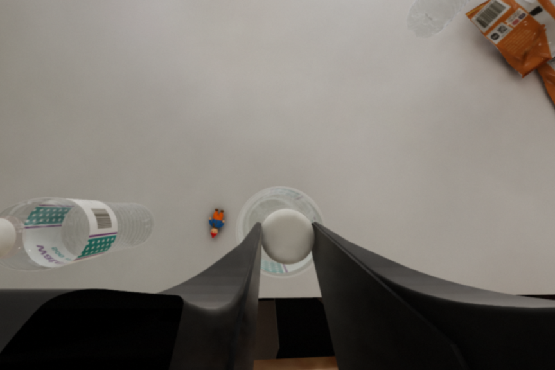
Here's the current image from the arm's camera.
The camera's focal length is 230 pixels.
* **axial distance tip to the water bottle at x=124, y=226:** 8.1 cm.
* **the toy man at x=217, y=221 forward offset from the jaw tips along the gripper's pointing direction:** 12.8 cm.
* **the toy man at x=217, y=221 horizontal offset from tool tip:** 7.9 cm to the left.
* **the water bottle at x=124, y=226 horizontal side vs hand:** Left.
